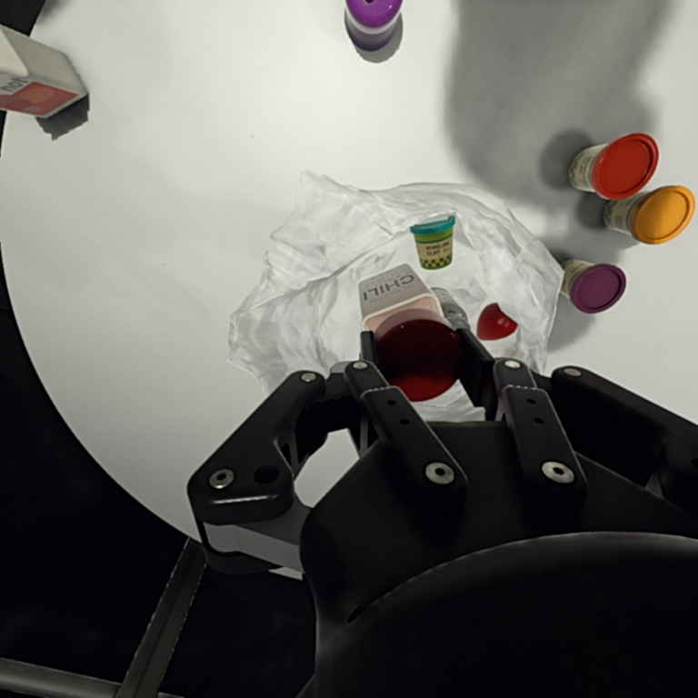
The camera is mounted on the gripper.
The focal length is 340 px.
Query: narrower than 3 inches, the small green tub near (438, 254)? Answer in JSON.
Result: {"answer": true}
